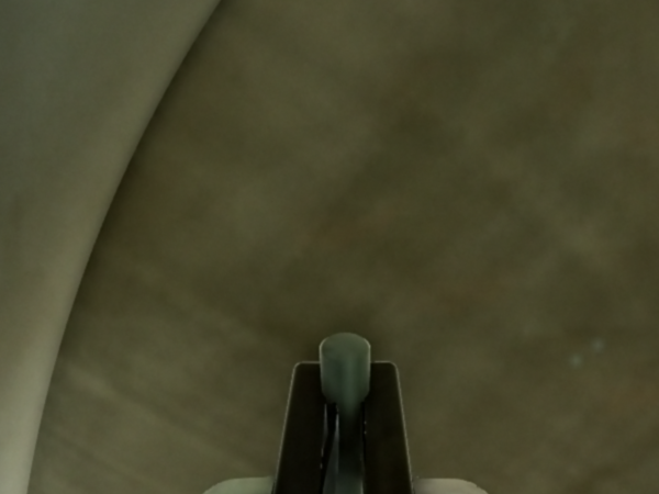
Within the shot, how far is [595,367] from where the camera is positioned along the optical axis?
9.9cm

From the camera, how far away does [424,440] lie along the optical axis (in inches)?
4.48

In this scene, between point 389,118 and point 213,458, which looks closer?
point 389,118

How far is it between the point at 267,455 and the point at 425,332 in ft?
0.202

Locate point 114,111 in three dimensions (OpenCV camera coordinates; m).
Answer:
(-0.034, -0.023, 0.066)

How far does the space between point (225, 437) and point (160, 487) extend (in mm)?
44

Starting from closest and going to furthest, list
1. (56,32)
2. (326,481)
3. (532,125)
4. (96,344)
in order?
(56,32) → (326,481) → (532,125) → (96,344)

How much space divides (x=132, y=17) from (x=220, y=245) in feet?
0.176

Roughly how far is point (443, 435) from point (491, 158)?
7.4cm

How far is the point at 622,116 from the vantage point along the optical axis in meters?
0.075

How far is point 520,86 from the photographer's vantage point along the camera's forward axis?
0.076 metres

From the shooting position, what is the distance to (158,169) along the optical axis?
0.090 m

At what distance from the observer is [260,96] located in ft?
0.270

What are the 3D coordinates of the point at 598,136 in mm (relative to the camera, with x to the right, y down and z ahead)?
(52, -23, 78)

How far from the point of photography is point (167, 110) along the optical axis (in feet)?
0.277

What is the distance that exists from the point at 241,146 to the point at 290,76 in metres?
0.017

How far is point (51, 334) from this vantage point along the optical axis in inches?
3.88

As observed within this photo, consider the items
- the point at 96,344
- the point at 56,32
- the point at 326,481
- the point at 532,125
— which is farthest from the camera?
the point at 96,344

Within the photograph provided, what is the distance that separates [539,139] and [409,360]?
5.7cm

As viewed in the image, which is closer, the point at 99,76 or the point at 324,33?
the point at 99,76

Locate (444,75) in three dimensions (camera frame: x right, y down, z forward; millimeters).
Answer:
(20, -32, 77)

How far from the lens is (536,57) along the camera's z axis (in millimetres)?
74
